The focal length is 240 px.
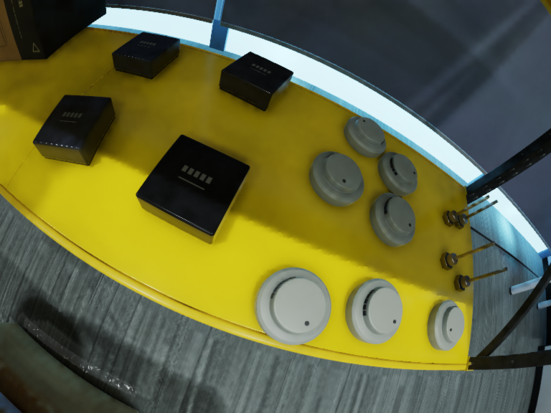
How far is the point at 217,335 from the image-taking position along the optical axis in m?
0.437

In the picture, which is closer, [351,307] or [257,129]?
[351,307]

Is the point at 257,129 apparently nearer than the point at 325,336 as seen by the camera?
No

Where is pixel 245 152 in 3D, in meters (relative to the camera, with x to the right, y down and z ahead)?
(-0.048, -0.085, 0.369)

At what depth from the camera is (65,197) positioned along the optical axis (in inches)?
9.91

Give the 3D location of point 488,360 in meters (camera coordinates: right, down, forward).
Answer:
(0.431, 0.311, 0.274)

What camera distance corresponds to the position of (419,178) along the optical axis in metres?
0.483

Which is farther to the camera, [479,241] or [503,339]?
[479,241]

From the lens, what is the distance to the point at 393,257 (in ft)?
1.210

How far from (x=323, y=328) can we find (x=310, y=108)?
0.404 metres

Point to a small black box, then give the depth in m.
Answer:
(194, 183), 0.270 m

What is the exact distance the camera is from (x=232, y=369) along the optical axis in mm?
413

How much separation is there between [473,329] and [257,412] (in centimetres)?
84.6

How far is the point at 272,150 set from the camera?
0.386 metres

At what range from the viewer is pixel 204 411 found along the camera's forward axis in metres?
0.354

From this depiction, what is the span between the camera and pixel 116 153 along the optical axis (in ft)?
0.994

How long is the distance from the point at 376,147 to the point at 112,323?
0.649 meters

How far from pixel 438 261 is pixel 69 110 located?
0.715 m
